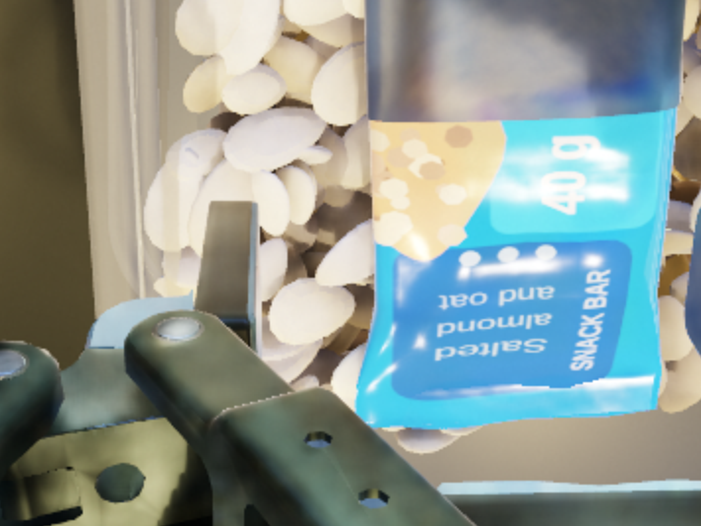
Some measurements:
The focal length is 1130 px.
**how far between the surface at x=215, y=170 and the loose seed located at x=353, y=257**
approx. 30 mm

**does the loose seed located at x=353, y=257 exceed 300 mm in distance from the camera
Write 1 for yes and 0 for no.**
0

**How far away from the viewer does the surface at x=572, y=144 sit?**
approx. 192 mm

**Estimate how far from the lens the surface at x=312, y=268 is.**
approx. 220 mm

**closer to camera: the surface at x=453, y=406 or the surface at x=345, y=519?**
the surface at x=345, y=519

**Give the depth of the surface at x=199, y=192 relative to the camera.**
approx. 199 mm

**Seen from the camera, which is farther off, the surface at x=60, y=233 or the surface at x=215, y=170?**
the surface at x=60, y=233

